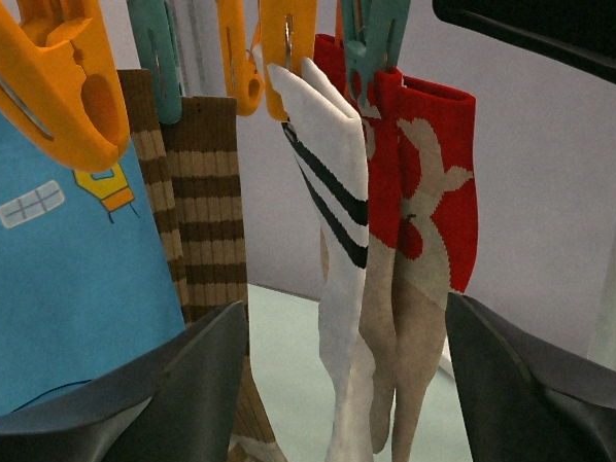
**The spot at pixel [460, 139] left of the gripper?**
no

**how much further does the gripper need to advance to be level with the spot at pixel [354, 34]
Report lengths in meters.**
0.119

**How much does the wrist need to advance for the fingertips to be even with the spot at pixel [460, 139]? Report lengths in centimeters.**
7.0

